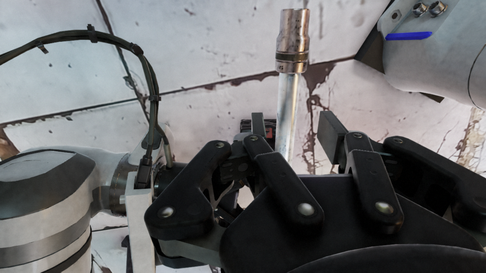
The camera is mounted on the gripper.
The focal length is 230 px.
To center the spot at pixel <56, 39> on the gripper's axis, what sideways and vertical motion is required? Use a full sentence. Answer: Aligning the claw with the spot at pixel <56, 39> in the gripper's frame takes 22.6 cm left and 4.8 cm up.
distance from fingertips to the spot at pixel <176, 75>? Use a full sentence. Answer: The straight-line distance between the gripper tips and the spot at pixel <176, 75> is 28.1 cm.
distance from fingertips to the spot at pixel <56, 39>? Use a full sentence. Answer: The straight-line distance between the gripper tips and the spot at pixel <56, 39> is 25.0 cm.
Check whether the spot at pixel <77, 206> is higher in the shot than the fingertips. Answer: No.
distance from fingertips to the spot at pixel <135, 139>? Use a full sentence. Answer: The straight-line distance between the gripper tips and the spot at pixel <135, 139> is 37.0 cm.
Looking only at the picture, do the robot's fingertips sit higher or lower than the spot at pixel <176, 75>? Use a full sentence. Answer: The robot's fingertips are lower in the picture.
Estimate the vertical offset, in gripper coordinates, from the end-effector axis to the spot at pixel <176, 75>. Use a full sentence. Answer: In the gripper's frame, the vertical correction needed to align with the spot at pixel <176, 75> is 2.4 cm down.
